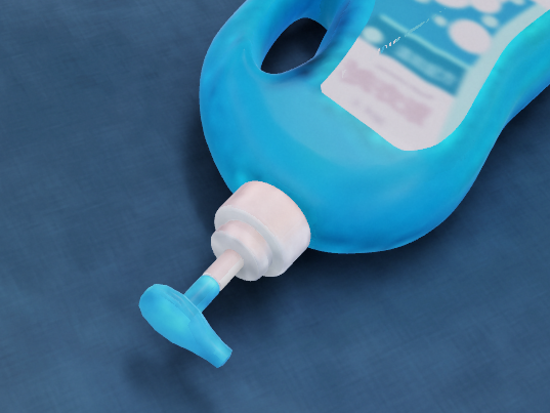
<question>The surface at 156,411 closer than 40cm to the lens? Format: JSON</question>
<answer>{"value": true}</answer>
<question>Give me the direct distance from the surface at 388,343 to the surface at 202,270. (Unit: cm) Format: JSON</question>
<answer>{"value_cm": 8.1}</answer>
<question>Distance of the surface at 240,125 from the lens, in cm? Format: JSON</question>
<answer>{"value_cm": 36.1}</answer>
<question>Would you say the surface at 96,397 sits under 20cm away from the camera? Format: JSON</question>
<answer>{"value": false}</answer>
<question>Calculate the distance from the surface at 240,125 to the surface at 481,300. (Unit: cm) Format: JSON</question>
<answer>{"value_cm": 12.7}</answer>
